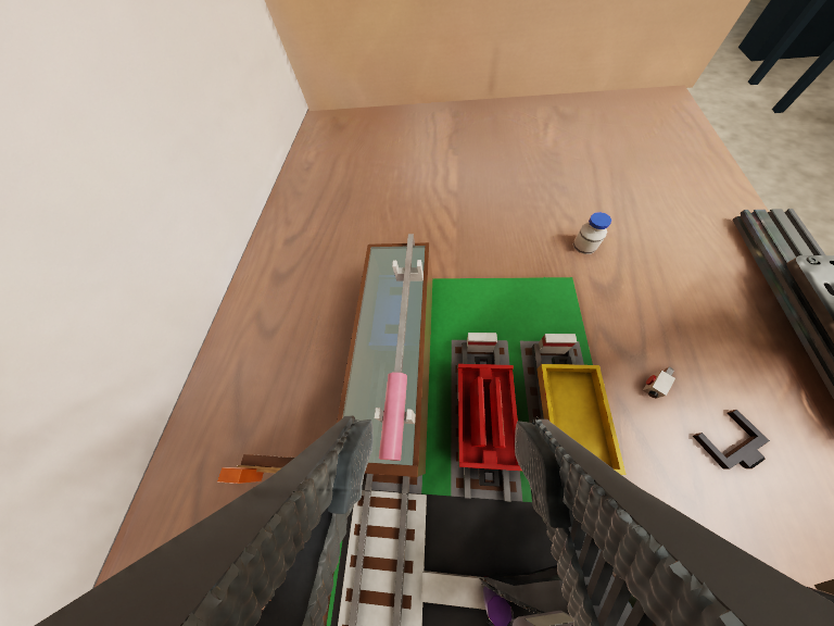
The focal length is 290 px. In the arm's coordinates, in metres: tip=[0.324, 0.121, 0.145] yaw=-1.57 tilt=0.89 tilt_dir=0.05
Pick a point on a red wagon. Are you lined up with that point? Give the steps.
Red wagon: at (477, 408)
Spot straight below the gripper: (447, 455)
Error right in the image ≈ 0.028 m
Error up in the image ≈ 0.039 m
Image right, in the arm's axes = (cos(yaw), sin(yaw)) = (cos(-1.57), sin(-1.57)) = (0.001, -1.000)
Image up, in the arm's axes = (-sin(yaw), cos(yaw)) = (1.000, 0.001)
Move = error right × image right + error up × image up = 0.028 × (0.001, -1.000) + 0.039 × (1.000, 0.001) = (0.039, -0.028) m
Target = tip + move = (0.324, 0.121) + (0.039, -0.028) = (0.363, 0.093) m
Length of the move = √(0.039² + (-0.028)²) = 0.048 m
Lined up (within 0.02 m)? 0.048 ≥ 0.02, so no
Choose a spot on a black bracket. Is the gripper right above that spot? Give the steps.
Black bracket: at (744, 458)
Spot straight below the gripper: (447, 455)
Error right in the image ≈ 0.286 m
Error up in the image ≈ 0.006 m
Image right, in the arm's axes = (cos(yaw), sin(yaw)) = (cos(-1.57), sin(-1.57)) = (0.001, -1.000)
Image up, in the arm's axes = (-sin(yaw), cos(yaw)) = (1.000, 0.001)
Move = error right × image right + error up × image up = 0.286 × (0.001, -1.000) + 0.006 × (1.000, 0.001) = (0.006, -0.286) m
Target = tip + move = (0.324, 0.121) + (0.006, -0.286) = (0.330, -0.165) m
Length of the move = √(0.006² + (-0.286)²) = 0.286 m
Lined up (within 0.02 m)? 0.286 ≥ 0.02, so no
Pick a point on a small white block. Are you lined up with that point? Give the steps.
Small white block: at (654, 384)
Spot straight below the gripper: (447, 455)
Error right in the image ≈ 0.222 m
Error up in the image ≈ 0.075 m
Image right, in the arm's axes = (cos(yaw), sin(yaw)) = (cos(-1.57), sin(-1.57)) = (0.001, -1.000)
Image up, in the arm's axes = (-sin(yaw), cos(yaw)) = (1.000, 0.001)
Move = error right × image right + error up × image up = 0.222 × (0.001, -1.000) + 0.075 × (1.000, 0.001) = (0.075, -0.222) m
Target = tip + move = (0.324, 0.121) + (0.075, -0.222) = (0.399, -0.101) m
Length of the move = √(0.075² + (-0.222)²) = 0.234 m
Lined up (within 0.02 m)? 0.234 ≥ 0.02, so no
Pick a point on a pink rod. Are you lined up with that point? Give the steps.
Pink rod: at (395, 378)
Spot straight below the gripper: (447, 455)
Error right in the image ≈ -0.042 m
Error up in the image ≈ 0.054 m
Image right, in the arm's axes = (cos(yaw), sin(yaw)) = (cos(-1.57), sin(-1.57)) = (0.001, -1.000)
Image up, in the arm's axes = (-sin(yaw), cos(yaw)) = (1.000, 0.001)
Move = error right × image right + error up × image up = -0.042 × (0.001, -1.000) + 0.054 × (1.000, 0.001) = (0.054, 0.042) m
Target = tip + move = (0.324, 0.121) + (0.054, 0.042) = (0.378, 0.163) m
Length of the move = √(0.054² + 0.042²) = 0.068 m
Lined up (within 0.02 m)? 0.068 ≥ 0.02, so no
